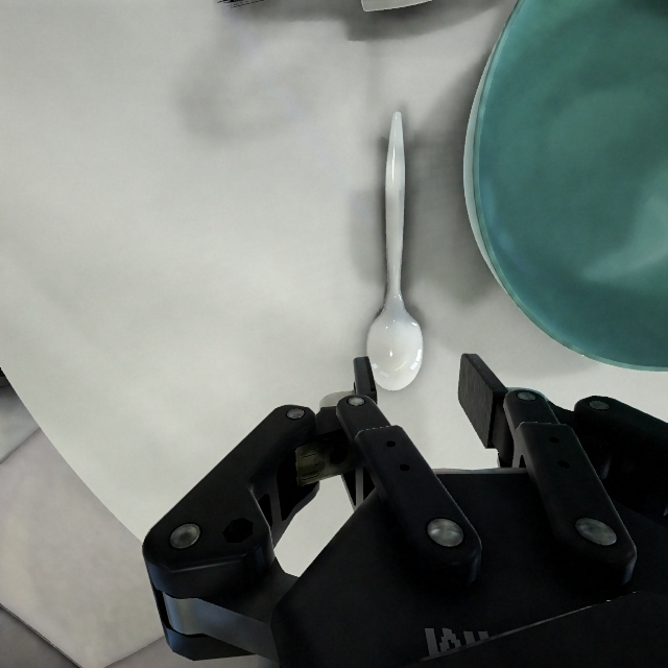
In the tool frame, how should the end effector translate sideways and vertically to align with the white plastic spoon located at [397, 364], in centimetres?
right 0.1 and down 1.5
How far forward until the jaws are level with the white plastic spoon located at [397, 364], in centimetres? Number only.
4.7
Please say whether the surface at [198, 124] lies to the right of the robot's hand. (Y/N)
N
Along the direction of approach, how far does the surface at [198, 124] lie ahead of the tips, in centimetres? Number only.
6.6
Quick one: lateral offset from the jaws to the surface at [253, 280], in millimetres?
left 78
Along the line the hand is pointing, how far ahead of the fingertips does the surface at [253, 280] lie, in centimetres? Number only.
6.4
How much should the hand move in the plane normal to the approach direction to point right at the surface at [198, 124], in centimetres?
left 10.0 and up 10.5
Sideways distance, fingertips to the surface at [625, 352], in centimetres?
right 9.2
